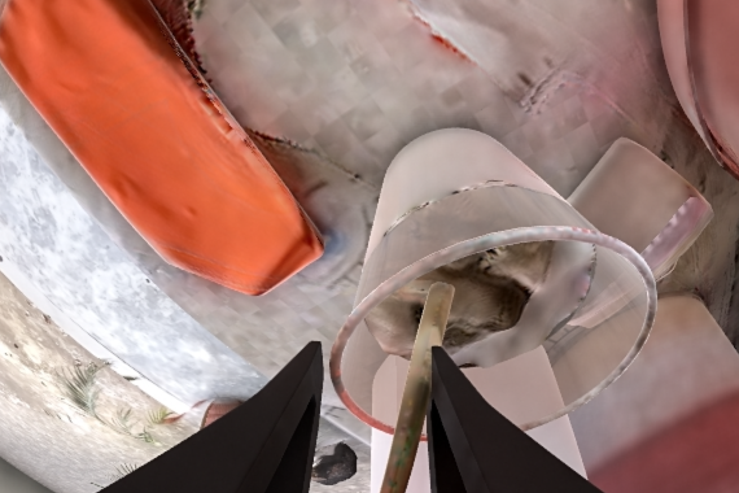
**Question:** Left/right offset of the orange bag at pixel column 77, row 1 with respect to the end effector? [meters]
**Answer:** 0.125 meters to the left

**Question:** aim check on pixel column 564, row 174, tolerance 0.05 meters
Reply YES or NO.
**Answer:** NO

**Question:** In this wrist-cam shot, is pixel column 730, row 243 right of the fingers? Reply YES or NO.
**Answer:** YES

**Question:** Sideways and up-down adjustment to point the claw at pixel column 703, row 87? [meters]
**Answer:** 0.135 meters to the right / 0.081 meters up

**Question:** In gripper-forward terms, how far away is the orange bag from the tips? [meters]
**Answer:** 0.056 meters

**Question:** What's the approach-axis offset to pixel column 730, row 243 from the fingertips? [meters]
**Answer:** 0.106 meters

**Question:** So how far away from us is pixel column 703, row 87 in this picture? [meters]
**Answer:** 0.121 meters

